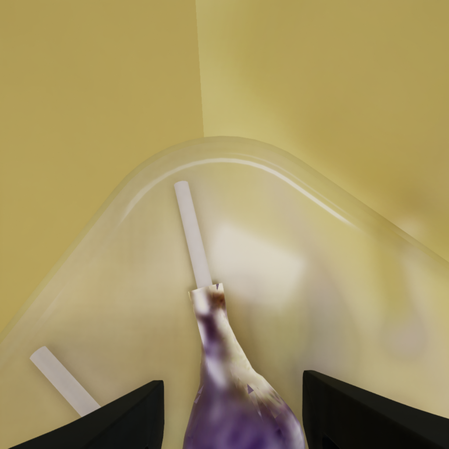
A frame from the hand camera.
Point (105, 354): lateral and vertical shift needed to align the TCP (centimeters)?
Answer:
3.5 cm left and 0.9 cm up should do it.
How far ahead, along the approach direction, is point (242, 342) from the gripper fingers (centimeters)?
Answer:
It's 0.8 cm.
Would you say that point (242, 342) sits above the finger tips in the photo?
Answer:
Yes.
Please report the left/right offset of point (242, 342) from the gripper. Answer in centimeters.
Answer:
Roughly 0.3 cm right.
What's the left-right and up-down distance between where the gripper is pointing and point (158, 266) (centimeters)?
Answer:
About 2.2 cm left and 3.3 cm up.
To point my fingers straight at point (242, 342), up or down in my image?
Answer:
Up, in the camera frame.
